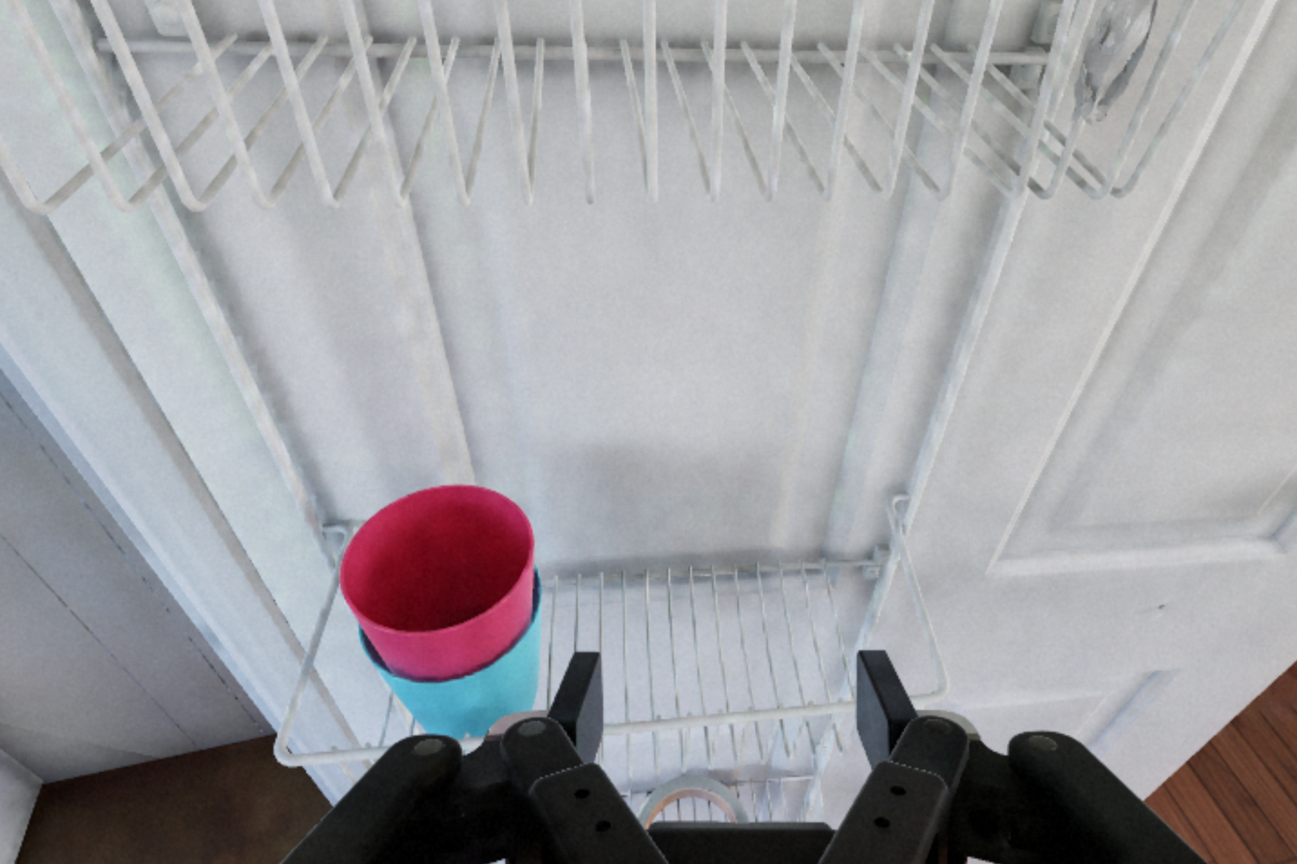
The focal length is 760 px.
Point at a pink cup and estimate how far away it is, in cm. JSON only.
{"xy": [441, 605], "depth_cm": 37.5}
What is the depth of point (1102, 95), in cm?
15.9
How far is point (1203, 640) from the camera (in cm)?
60.4
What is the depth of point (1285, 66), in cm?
29.6
